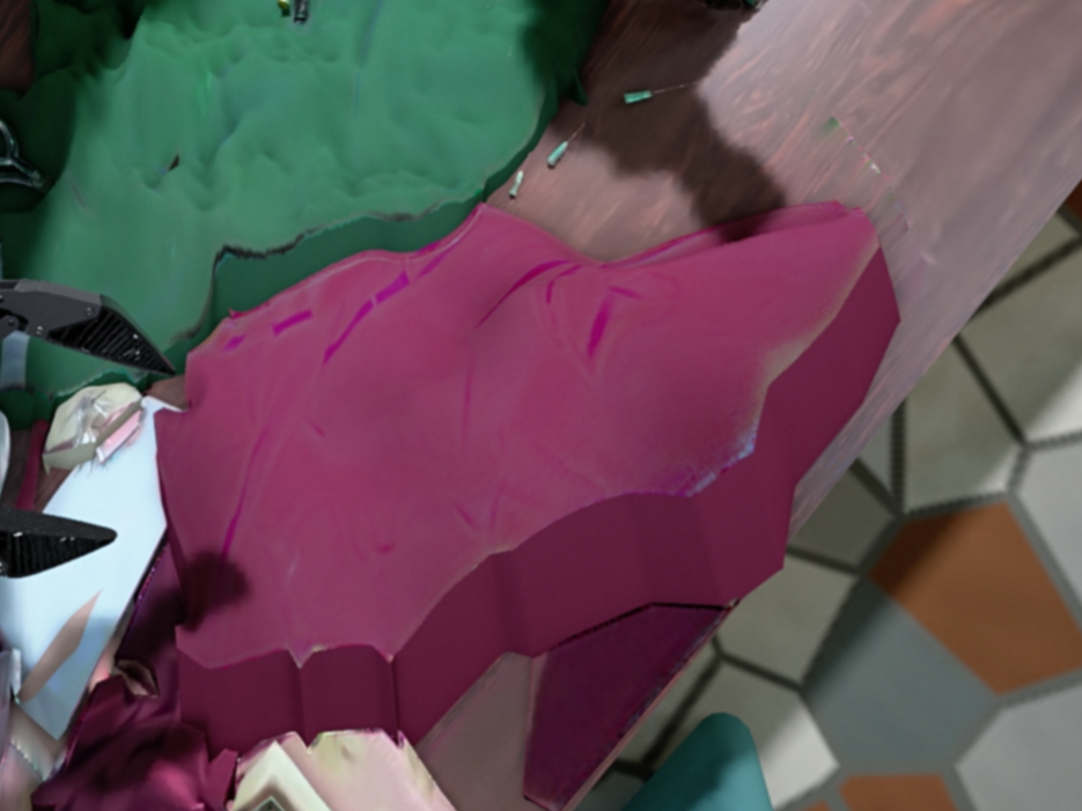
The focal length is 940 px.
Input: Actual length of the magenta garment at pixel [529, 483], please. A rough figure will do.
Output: 56 cm.
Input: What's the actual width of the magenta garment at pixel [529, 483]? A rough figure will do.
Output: 31 cm.
